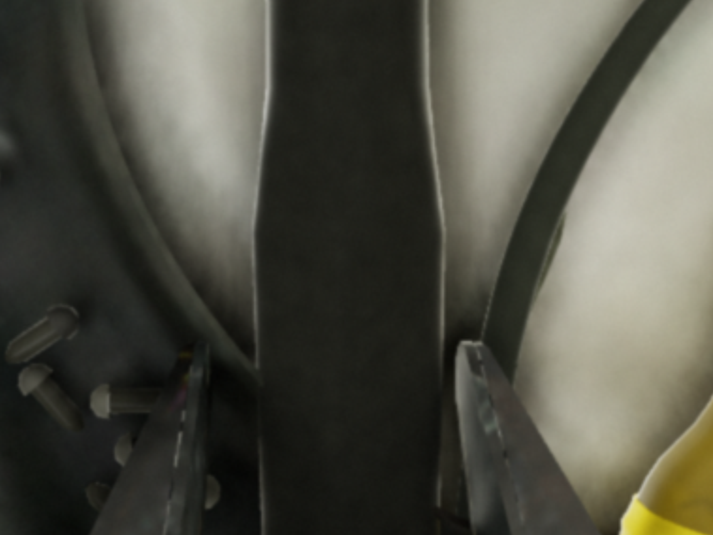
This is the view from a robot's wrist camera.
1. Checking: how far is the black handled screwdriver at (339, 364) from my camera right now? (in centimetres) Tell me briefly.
Estimated at 8.5cm.
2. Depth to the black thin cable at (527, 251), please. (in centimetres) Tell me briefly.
It's about 9.8cm away.
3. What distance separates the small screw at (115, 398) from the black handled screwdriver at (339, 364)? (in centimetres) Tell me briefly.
About 3.0cm.
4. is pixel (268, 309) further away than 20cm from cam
No
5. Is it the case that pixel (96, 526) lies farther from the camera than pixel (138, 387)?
No
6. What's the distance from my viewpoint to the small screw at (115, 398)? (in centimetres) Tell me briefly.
10.0cm.
